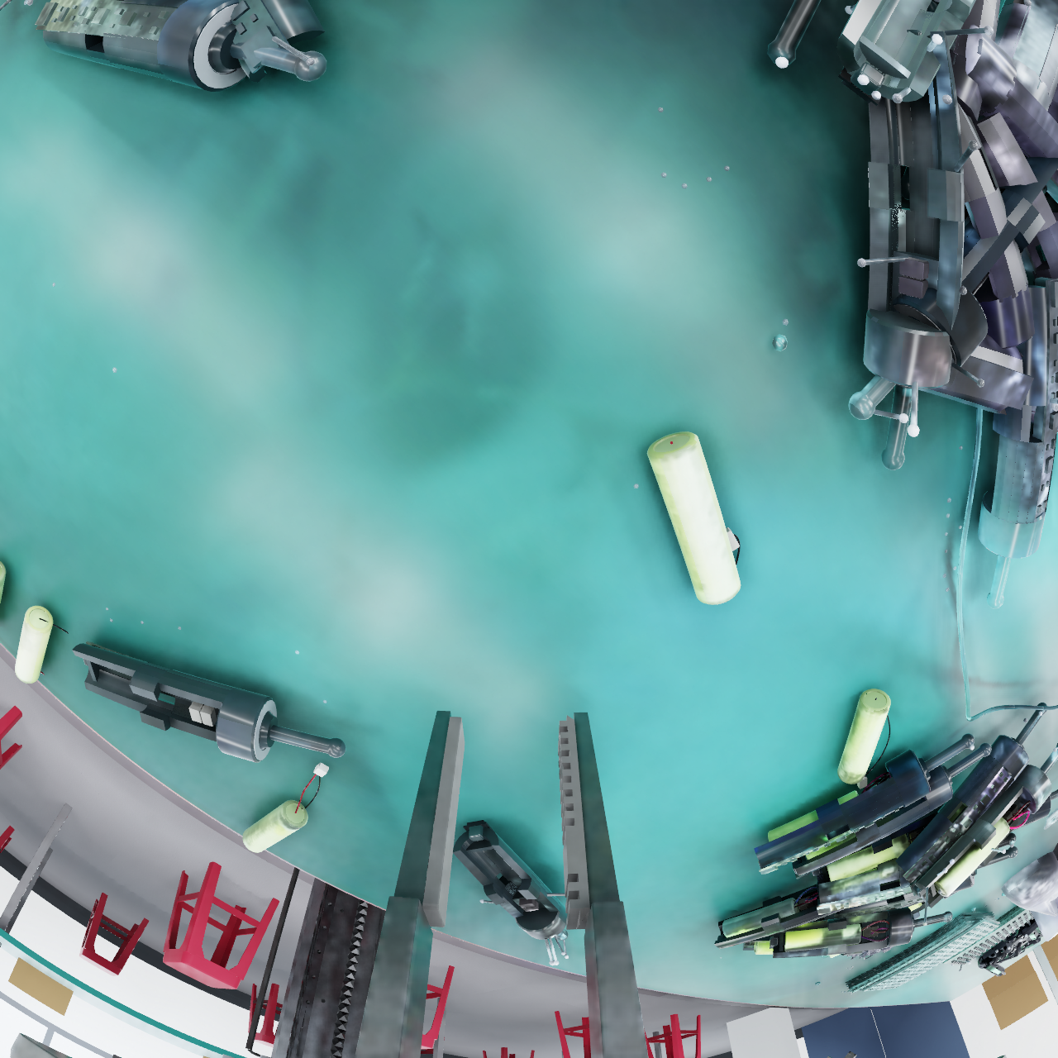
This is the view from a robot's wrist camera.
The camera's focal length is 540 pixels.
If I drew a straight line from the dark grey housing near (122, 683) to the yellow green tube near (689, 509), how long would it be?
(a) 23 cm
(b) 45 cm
a
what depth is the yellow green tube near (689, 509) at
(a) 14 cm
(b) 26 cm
a
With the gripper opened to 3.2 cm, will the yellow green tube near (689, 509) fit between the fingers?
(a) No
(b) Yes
b
